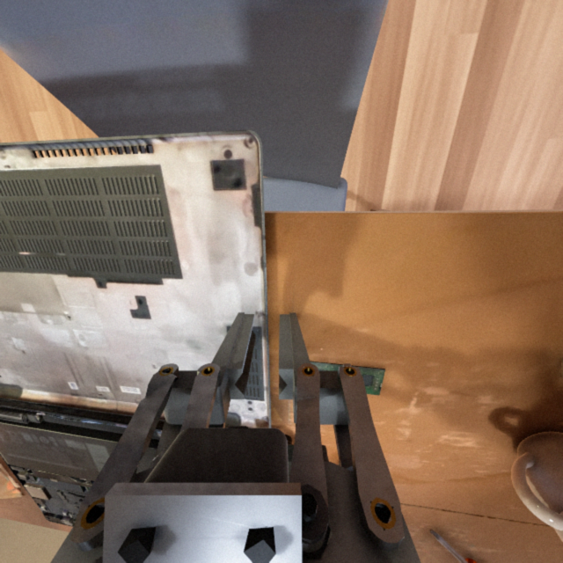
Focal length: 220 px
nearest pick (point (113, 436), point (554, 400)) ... point (554, 400)
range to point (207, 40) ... 0.214 metres
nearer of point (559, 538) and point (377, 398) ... point (377, 398)
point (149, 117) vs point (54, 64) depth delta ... 0.065 metres
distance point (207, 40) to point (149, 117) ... 0.156 metres
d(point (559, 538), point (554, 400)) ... 0.197 metres
